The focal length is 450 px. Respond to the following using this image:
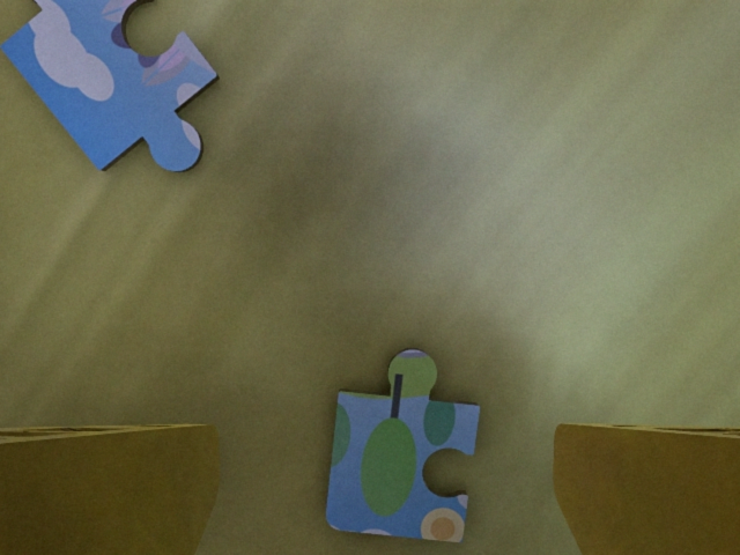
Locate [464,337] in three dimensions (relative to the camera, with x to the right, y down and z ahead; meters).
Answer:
(0.027, 0.017, 0.130)

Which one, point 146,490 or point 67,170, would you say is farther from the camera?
point 67,170

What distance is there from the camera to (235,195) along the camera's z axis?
127 millimetres

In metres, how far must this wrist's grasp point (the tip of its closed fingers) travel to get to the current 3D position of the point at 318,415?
0.049

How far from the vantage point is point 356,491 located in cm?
13.1

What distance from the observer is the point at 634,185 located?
126mm

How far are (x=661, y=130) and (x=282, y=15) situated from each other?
0.361 feet

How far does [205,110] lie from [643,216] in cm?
12.7

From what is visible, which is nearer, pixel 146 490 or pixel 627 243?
pixel 146 490

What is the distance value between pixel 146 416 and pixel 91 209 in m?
0.062

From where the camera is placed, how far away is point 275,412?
0.132 m

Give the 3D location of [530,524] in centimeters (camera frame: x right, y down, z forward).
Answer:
(4.8, 7.5, 13.5)

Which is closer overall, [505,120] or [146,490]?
[146,490]

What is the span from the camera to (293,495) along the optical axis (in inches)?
5.29

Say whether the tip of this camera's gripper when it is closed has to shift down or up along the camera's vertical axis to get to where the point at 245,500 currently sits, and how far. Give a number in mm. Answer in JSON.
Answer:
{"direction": "down", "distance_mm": 33}

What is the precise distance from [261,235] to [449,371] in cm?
6.7

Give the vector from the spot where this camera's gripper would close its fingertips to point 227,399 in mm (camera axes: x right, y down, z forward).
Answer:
(-45, 2, 45)

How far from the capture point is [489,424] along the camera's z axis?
13.2 cm

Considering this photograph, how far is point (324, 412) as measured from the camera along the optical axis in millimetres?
132

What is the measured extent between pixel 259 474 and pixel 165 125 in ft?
0.340

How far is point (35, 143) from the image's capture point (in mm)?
125

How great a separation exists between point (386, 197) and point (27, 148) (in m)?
0.102

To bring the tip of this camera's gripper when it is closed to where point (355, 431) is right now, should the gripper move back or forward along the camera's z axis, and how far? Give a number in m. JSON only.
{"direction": "forward", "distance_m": 0.043}

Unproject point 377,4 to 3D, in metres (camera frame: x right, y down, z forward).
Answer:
(0.002, -0.075, 0.122)

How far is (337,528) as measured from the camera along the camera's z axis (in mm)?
132
